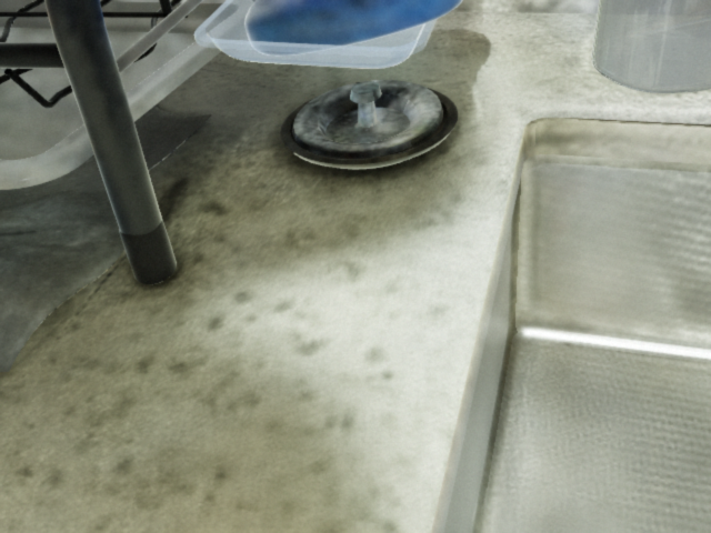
[request] Tell me how far into the scene the sink stopper at (406, 120) sits, measured from the camera.
[reply] 34.2 cm
[request] From the camera's point of view, is the spot at (310, 284) or the spot at (186, 73) farther away?
[reply] the spot at (186, 73)
[request] Tell me how far into the scene the spot at (433, 229) sits, measured from the camera.
[reply] 28.2 cm
[request] quick q: the spot at (413, 302) farther from cam than the spot at (421, 116)? (Y/N)
[reply] N
[request] depth from camera for the spot at (16, 455)
[reply] 21.4 cm
[request] Tell me the distance between the camera and the spot at (260, 341).
[reply] 24.2 cm
[request] Could you work out the distance between the sink stopper at (406, 120) and the spot at (433, 229)?
[reply] 8.2 cm
[request] how far apart the spot at (421, 116) and the spot at (260, 341)
[reply] 14.3 cm
